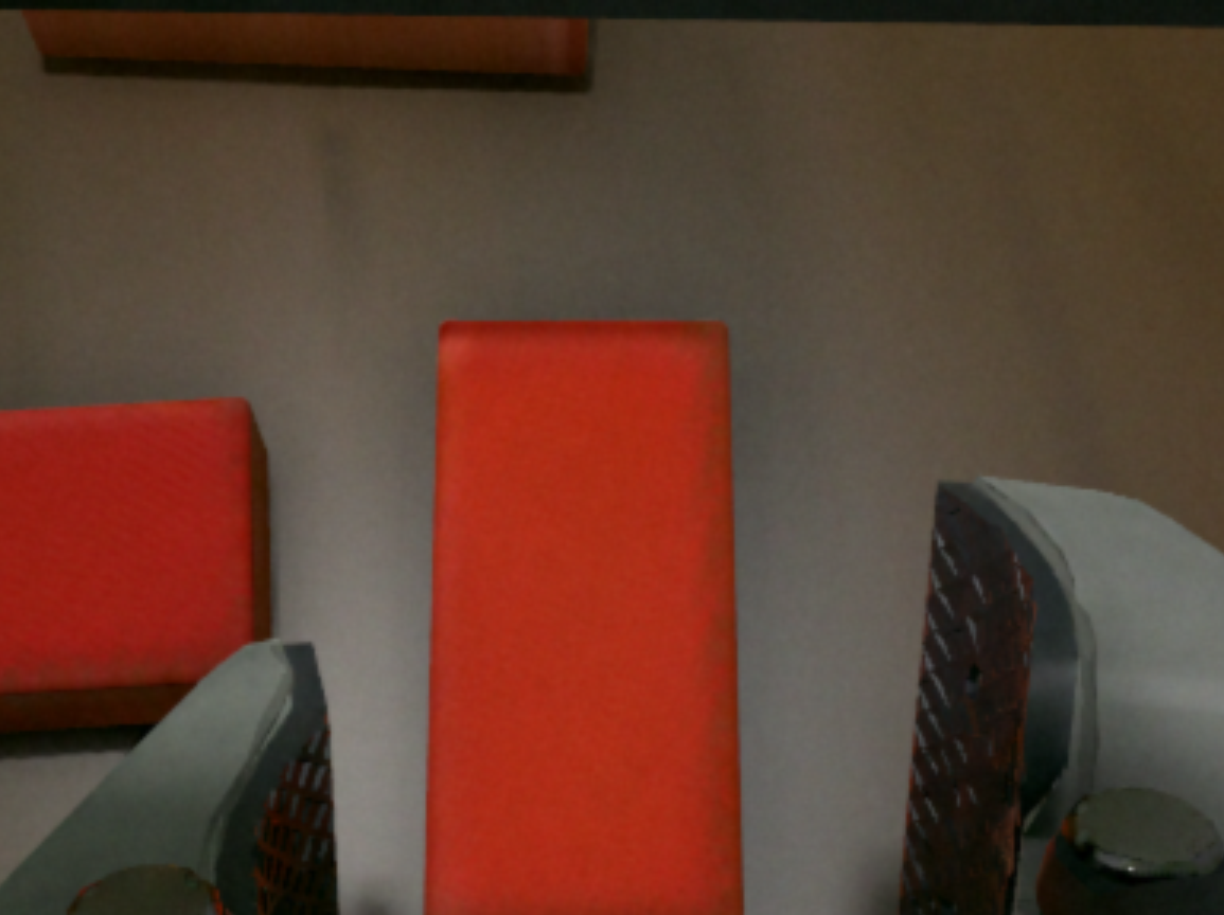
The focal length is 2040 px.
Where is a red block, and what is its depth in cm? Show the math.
Pixel: (602, 509)
Opposite edges: (429, 648), (737, 648)
Span in pixels = 737 - 429 = 308 px
True span ~ 2.9 cm
Depth = focal length * true span / span in pixels = 2040 * 2.9 / 308 = 19.2 cm
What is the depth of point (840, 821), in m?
0.199
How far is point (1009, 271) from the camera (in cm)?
21.8
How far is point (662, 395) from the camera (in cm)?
19.7
